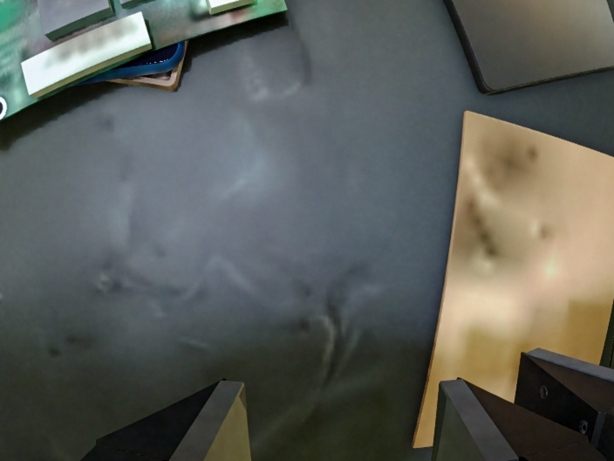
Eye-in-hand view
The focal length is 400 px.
jaw alignment to pixel (412, 146) = right: 31 millimetres, up: 81 millimetres
pixel (416, 255) left or right of hand = right
pixel (416, 255) camera distance = 168 millimetres
required lateral move for pixel (428, 167) = right
pixel (412, 146) along-axis distance ahead of gripper = 74 millimetres
Cam view up-or-down from the gripper axis for pixel (428, 167) = up
Own-frame vertical fingertip shift toward pixel (416, 255) = up
